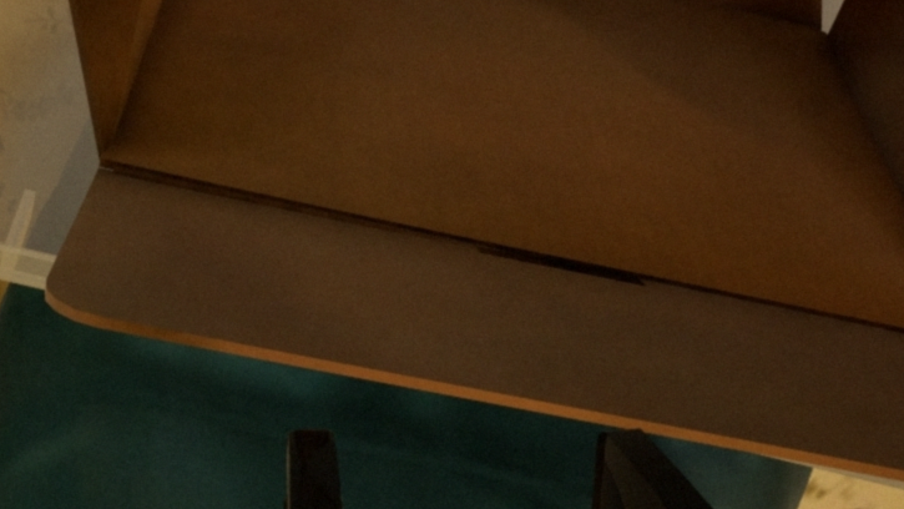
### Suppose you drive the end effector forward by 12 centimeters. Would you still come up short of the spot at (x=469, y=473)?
Yes.

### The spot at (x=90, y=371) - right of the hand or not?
No.

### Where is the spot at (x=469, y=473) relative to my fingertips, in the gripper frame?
3.5 centimeters right, 7.6 centimeters down, 16.6 centimeters forward.

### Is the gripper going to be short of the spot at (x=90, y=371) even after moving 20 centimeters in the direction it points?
No.

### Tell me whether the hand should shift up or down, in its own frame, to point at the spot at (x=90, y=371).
Down.

